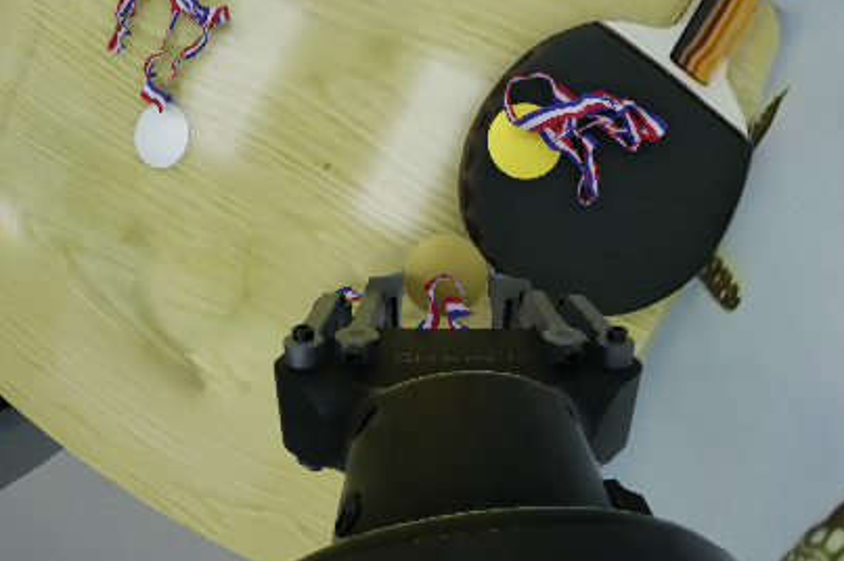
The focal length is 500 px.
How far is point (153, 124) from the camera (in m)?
0.266
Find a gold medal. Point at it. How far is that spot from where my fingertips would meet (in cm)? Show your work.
Where the fingertips would meet: pixel (444, 275), depth ~ 23.4 cm
Gold medal: pixel (434, 258), depth ~ 23.0 cm
Ahead = object depth - fingertip depth = 23.0 - 23.4 = -0.4 cm
Right of the fingertips ~ -0.5 cm
Down from the fingertips ~ -0.8 cm
Distance = sqrt(ahead**2 + right**2 + down**2) = sqrt((-0.4)**2 + (-0.5)**2 + (-0.8)**2) = 1.0 cm
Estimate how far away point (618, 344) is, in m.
0.115
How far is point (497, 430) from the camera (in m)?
0.071
